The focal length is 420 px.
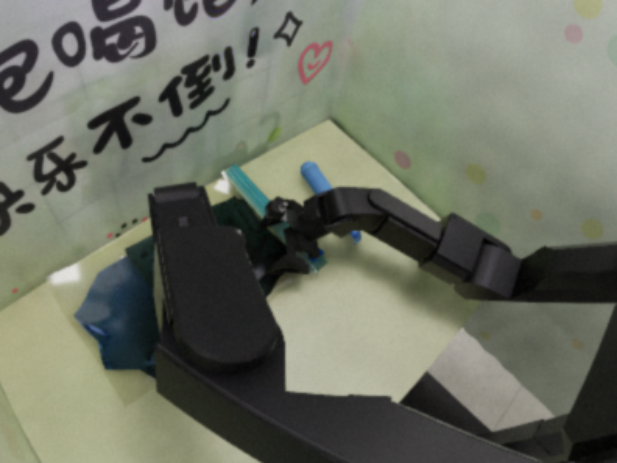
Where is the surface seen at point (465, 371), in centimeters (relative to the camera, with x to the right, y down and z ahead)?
(62.9, 58.5, 155.5)

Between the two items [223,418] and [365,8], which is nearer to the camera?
[223,418]

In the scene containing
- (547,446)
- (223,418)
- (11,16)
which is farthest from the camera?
(547,446)

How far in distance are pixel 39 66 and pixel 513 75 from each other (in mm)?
741

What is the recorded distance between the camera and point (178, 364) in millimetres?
290

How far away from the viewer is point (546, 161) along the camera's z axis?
68.6 cm

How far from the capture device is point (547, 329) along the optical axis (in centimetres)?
90.6

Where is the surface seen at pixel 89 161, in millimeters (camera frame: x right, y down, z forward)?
(-346, -103, 587)

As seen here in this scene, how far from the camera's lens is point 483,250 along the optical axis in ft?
2.393

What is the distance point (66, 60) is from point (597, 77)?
2.583 feet

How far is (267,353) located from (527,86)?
635 millimetres

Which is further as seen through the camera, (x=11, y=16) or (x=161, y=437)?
(x=161, y=437)

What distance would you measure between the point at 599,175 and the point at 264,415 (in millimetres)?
688

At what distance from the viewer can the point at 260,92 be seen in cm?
78.5

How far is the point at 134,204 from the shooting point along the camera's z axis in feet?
2.480

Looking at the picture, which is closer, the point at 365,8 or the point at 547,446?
the point at 547,446

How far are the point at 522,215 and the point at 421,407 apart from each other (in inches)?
28.81

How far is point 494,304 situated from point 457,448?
32.42 inches

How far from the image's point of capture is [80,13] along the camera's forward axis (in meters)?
0.402

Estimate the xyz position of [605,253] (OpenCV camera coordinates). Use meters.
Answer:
(0.441, 0.043, 0.511)

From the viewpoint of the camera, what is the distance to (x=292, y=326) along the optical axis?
30.25 inches

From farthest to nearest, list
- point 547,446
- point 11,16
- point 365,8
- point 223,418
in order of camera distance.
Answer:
point 365,8, point 547,446, point 11,16, point 223,418

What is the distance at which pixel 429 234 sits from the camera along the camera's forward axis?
27.81 inches
